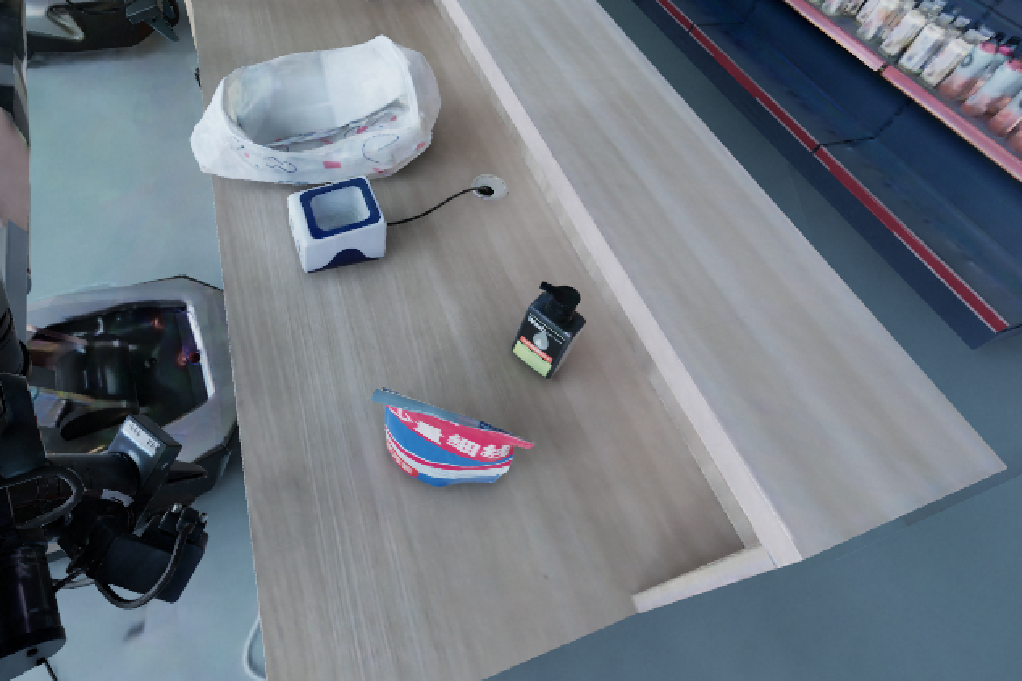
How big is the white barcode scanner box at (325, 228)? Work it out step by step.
Real span ≈ 11.7 cm
Edge pixels: (294, 237), (382, 213)
Span in the image = sqrt((382 - 294)^2 + (237 - 213)^2) = 91 px
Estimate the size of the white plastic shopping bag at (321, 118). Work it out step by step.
Real span ≈ 36.0 cm
Edge pixels: (192, 147), (438, 93)
Span in the image = sqrt((438 - 192)^2 + (147 - 93)^2) = 252 px
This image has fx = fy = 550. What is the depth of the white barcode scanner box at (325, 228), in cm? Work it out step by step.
Depth = focal length * real span / span in the image = 550 * 11.7 / 91 = 70.7 cm
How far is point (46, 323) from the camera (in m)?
1.160
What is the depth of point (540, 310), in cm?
61.3
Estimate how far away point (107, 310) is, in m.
1.199
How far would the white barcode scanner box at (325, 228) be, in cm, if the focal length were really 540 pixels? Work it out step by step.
Depth = focal length * real span / span in the image = 540 * 11.7 / 91 = 69.4 cm
